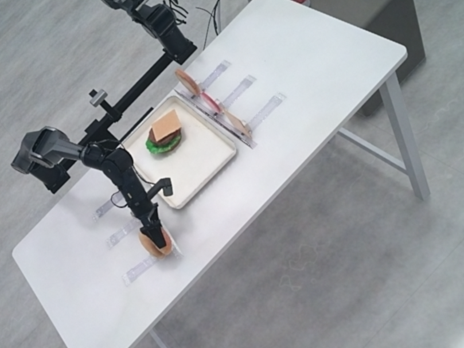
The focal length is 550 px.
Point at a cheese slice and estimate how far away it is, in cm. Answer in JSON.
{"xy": [168, 121], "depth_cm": 163.4}
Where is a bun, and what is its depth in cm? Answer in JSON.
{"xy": [183, 79], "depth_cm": 164.3}
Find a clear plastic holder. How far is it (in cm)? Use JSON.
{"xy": [223, 124], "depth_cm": 159.7}
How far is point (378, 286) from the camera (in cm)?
194.4
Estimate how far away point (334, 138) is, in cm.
232.3
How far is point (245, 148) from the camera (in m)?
1.518
